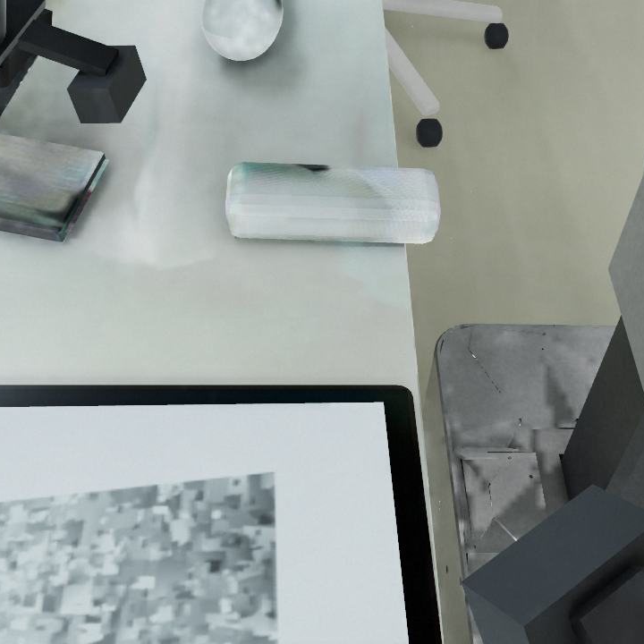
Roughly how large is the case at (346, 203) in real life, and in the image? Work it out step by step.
Real size ≈ 12.7 cm
Edge pixels: (226, 199), (439, 207)
Size in pixels = √((439 - 226)² + (207 - 199)²) = 213 px
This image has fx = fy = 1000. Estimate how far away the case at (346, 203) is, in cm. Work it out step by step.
Distance from the camera = focal length · real size / size in pixels = 1000 · 12.7 / 213 = 59.6 cm
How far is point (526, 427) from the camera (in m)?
1.121
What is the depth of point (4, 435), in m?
0.498
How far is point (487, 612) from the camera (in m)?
0.222
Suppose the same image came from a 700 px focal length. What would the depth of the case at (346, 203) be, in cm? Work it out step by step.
Distance from the camera = focal length · real size / size in pixels = 700 · 12.7 / 213 = 41.7 cm
